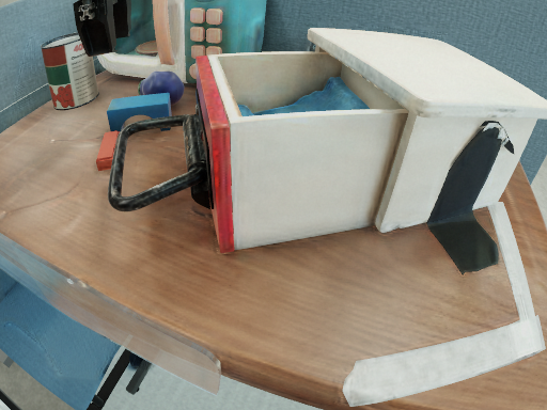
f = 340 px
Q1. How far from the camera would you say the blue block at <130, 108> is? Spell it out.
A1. Two hundred eighty-nine millimetres

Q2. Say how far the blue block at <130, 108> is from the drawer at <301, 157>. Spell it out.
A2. One hundred ninety-seven millimetres

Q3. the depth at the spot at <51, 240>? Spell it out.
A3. Two hundred two millimetres

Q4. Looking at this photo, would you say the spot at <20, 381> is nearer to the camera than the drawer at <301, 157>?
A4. No

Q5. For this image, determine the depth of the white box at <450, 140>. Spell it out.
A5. One hundred eighty-three millimetres

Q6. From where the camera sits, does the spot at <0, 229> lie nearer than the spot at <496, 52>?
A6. Yes

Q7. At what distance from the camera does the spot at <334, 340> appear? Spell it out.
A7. One hundred sixty-three millimetres

